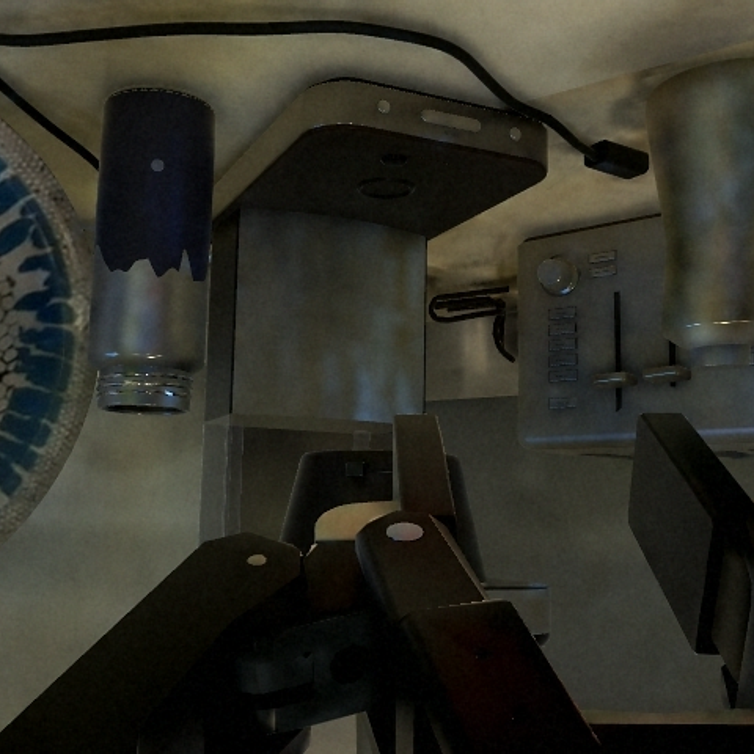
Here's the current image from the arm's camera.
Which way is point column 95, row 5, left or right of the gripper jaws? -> left
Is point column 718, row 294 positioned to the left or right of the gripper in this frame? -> right
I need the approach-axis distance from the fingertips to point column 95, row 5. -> 40.6 centimeters
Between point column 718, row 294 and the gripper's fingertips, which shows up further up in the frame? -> point column 718, row 294
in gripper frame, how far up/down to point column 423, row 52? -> up: 4.4 centimeters
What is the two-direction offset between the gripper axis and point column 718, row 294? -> right: 17.7 centimeters; down: 8.4 centimeters
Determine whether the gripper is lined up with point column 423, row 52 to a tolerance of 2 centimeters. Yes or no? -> no
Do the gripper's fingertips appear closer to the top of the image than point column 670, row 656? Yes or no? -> yes
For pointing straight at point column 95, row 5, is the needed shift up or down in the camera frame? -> up
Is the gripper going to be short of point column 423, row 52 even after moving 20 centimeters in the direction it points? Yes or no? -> yes
